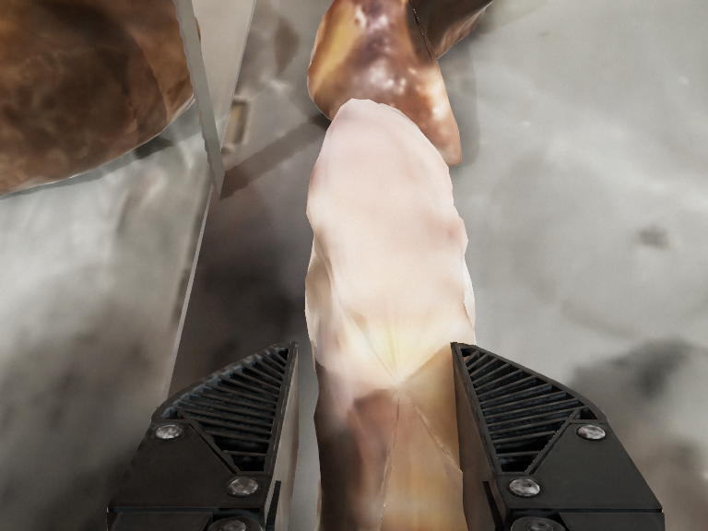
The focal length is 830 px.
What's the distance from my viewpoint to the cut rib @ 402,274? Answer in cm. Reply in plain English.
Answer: 19.7 cm from the camera.
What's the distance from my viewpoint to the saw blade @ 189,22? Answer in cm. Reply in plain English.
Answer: 26.0 cm from the camera.
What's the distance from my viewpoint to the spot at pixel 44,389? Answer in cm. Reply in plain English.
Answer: 27.5 cm from the camera.
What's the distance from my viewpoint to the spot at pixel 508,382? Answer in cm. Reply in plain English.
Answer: 17.2 cm from the camera.
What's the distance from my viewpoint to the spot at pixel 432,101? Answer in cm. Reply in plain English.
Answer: 32.8 cm from the camera.
